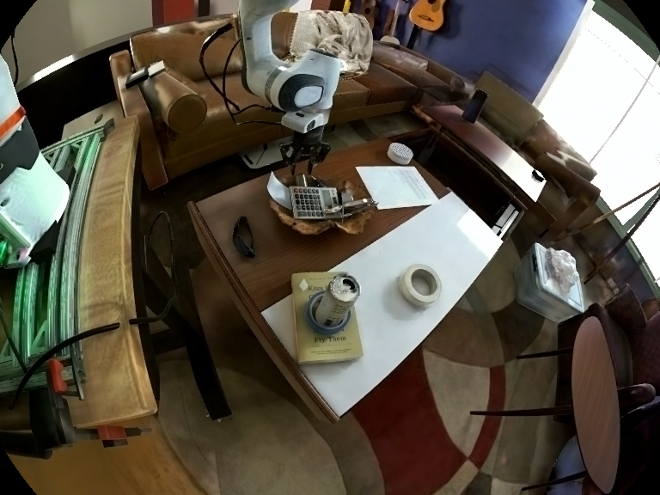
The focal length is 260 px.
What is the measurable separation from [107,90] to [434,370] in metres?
2.362

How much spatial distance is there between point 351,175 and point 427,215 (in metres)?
0.301

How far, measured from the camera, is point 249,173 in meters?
1.411

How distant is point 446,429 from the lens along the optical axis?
825 millimetres

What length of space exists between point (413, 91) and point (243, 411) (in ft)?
7.596

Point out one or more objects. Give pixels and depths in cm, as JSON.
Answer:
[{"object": "metal measuring spoons", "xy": [330, 208], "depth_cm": 73.3}, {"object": "translucent storage box", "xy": [557, 304], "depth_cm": 109.1}, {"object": "white paper sheet", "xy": [397, 180], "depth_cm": 95.5}, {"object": "plastic bag", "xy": [562, 272], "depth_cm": 105.6}]

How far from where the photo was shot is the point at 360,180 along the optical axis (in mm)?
908

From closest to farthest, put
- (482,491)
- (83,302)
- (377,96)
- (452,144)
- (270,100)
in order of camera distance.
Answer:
1. (83,302)
2. (270,100)
3. (482,491)
4. (452,144)
5. (377,96)

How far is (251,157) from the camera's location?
1.442 meters

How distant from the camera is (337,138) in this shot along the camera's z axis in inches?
69.67

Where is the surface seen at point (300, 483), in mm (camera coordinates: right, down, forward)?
(-101, 806, 646)

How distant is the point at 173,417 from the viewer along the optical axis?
26.93 inches

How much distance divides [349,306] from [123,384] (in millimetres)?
362

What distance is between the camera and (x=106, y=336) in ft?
0.686

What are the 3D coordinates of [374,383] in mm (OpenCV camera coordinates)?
(100, 306, 536)

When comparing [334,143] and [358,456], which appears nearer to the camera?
[358,456]

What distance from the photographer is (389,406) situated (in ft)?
2.824

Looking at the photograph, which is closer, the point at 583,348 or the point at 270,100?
the point at 270,100
